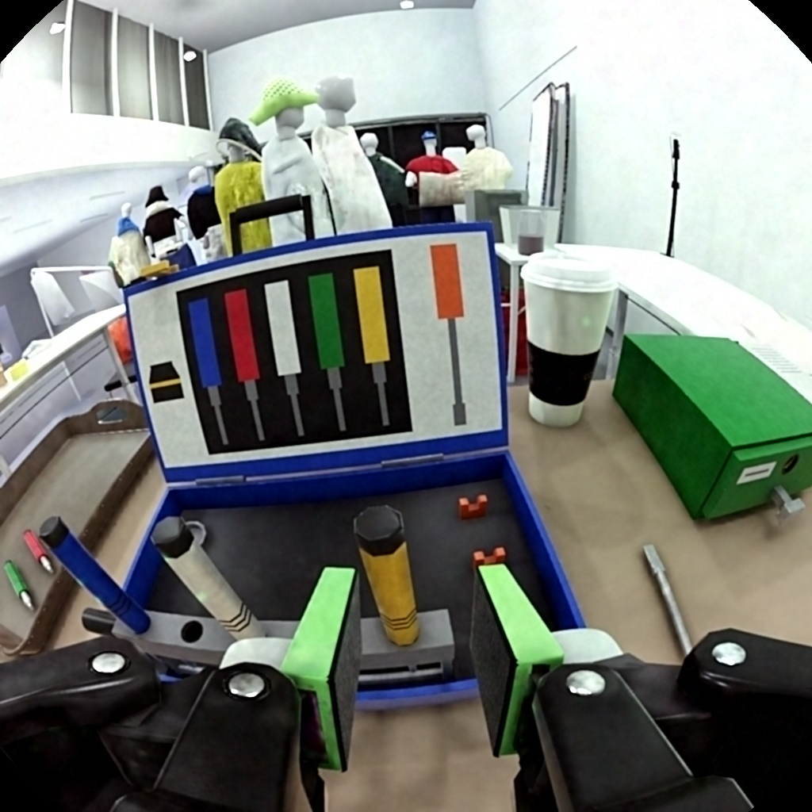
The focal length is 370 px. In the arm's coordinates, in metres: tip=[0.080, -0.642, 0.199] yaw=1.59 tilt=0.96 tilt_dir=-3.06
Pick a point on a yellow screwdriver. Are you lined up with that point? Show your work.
Yellow screwdriver: pixel (399, 612)
Spot straight below the gripper: (433, 710)
Offset right in the picture ≈ -0.009 m
Offset up in the picture ≈ 0.017 m
Picture right, in the arm's axes = (cos(yaw), sin(yaw)) = (cos(1.59), sin(1.59)) = (-0.019, 1.000)
Picture up, in the arm's axes = (-sin(yaw), cos(yaw)) = (-1.000, -0.019)
Move = offset right × picture right + offset up × picture up = -0.009 × (-0.019, 1.000) + 0.017 × (-1.000, -0.019) = (-0.017, -0.009) m
Goal = tip + move = (0.080, -0.642) + (-0.017, -0.009) = (0.063, -0.651) m
Length of the move = √((-0.017)² + (-0.009)²) = 0.019 m
Lined up (within 0.02 m)? 0.019 < 0.02, so yes
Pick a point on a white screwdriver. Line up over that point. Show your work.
White screwdriver: pixel (178, 543)
Spot straight below the gripper: (433, 710)
Offset right in the picture ≈ -0.073 m
Offset up in the picture ≈ 0.016 m
Picture right, in the arm's axes = (cos(yaw), sin(yaw)) = (cos(1.59), sin(1.59)) = (-0.019, 1.000)
Picture up, in the arm's axes = (-sin(yaw), cos(yaw)) = (-1.000, -0.019)
Move = offset right × picture right + offset up × picture up = -0.073 × (-0.019, 1.000) + 0.016 × (-1.000, -0.019) = (-0.015, -0.073) m
Goal = tip + move = (0.080, -0.642) + (-0.015, -0.073) = (0.065, -0.715) m
Length of the move = √((-0.015)² + (-0.073)²) = 0.075 m
Already lined up (within 0.02 m)? 0.075 ≥ 0.02, so no
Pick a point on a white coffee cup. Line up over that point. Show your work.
White coffee cup: pixel (557, 374)
Spot straight below the gripper: (433, 710)
Offset right in the picture ≈ 0.138 m
Offset up in the picture ≈ 0.256 m
Picture right, in the arm's axes = (cos(yaw), sin(yaw)) = (cos(1.59), sin(1.59)) = (-0.019, 1.000)
Picture up, in the arm's axes = (-sin(yaw), cos(yaw)) = (-1.000, -0.019)
Move = offset right × picture right + offset up × picture up = 0.138 × (-0.019, 1.000) + 0.256 × (-1.000, -0.019) = (-0.259, 0.133) m
Goal = tip + move = (0.080, -0.642) + (-0.259, 0.133) = (-0.179, -0.509) m
Length of the move = √((-0.259)² + 0.133²) = 0.291 m
Already lined up (within 0.02 m)? 0.291 ≥ 0.02, so no
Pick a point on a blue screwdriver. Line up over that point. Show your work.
Blue screwdriver: pixel (63, 546)
Spot straight below the gripper: (433, 710)
Offset right in the picture ≈ -0.140 m
Offset up in the picture ≈ 0.011 m
Picture right, in the arm's axes = (cos(yaw), sin(yaw)) = (cos(1.59), sin(1.59)) = (-0.019, 1.000)
Picture up, in the arm's axes = (-sin(yaw), cos(yaw)) = (-1.000, -0.019)
Move = offset right × picture right + offset up × picture up = -0.140 × (-0.019, 1.000) + 0.011 × (-1.000, -0.019) = (-0.008, -0.140) m
Goal = tip + move = (0.080, -0.642) + (-0.008, -0.140) = (0.072, -0.782) m
Length of the move = √((-0.008)² + (-0.140)²) = 0.140 m
Already lined up (within 0.02 m)? 0.140 ≥ 0.02, so no
